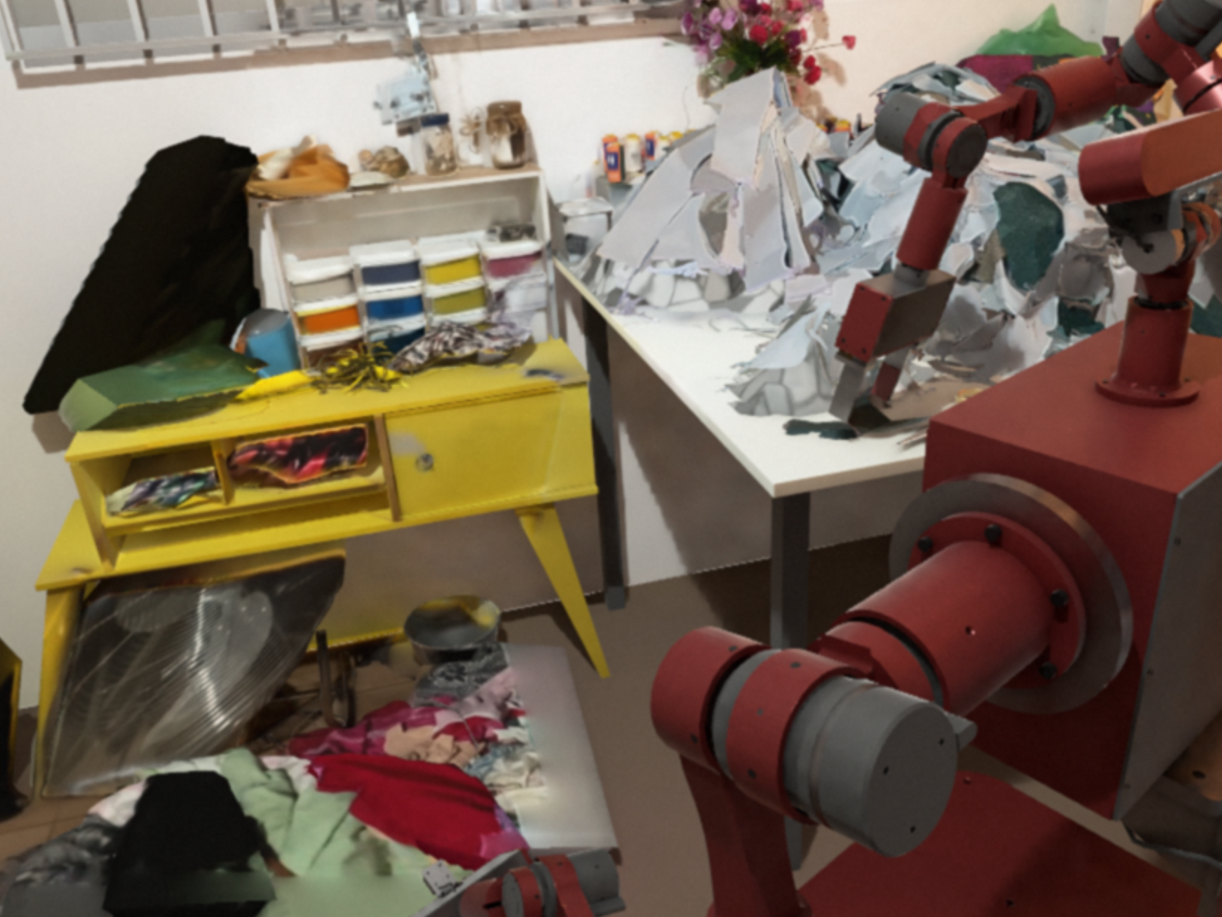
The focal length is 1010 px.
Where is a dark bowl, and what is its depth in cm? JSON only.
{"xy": [455, 616], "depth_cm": 228.5}
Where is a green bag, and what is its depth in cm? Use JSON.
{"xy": [148, 404], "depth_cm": 168.2}
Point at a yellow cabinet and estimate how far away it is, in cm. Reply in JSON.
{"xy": [513, 434], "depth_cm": 187.1}
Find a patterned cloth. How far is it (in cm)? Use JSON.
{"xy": [441, 346], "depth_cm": 190.7}
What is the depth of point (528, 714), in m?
1.939
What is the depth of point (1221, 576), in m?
0.725
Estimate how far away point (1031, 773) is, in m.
0.782
